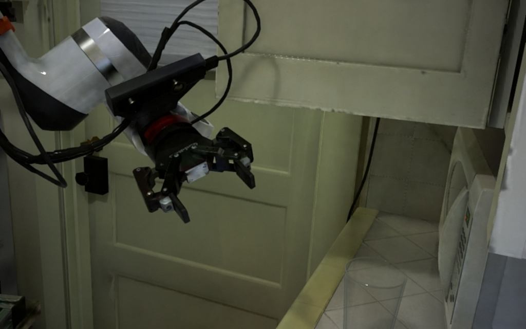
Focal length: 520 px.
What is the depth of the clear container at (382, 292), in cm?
70.5
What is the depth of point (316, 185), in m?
1.424
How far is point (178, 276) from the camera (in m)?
1.759
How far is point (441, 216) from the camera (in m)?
1.156
